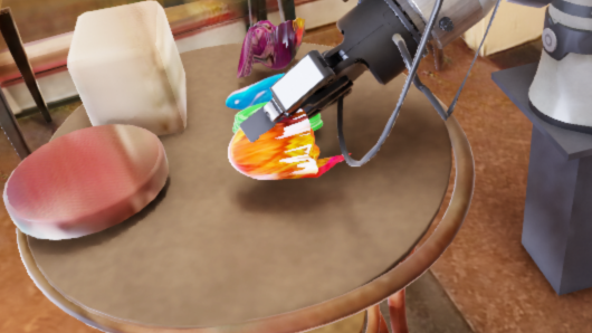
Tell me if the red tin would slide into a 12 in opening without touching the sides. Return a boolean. true
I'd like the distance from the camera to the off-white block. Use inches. The camera is 26.5 in from the off-white block.
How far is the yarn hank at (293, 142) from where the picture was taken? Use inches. Estimated at 22.3 in.
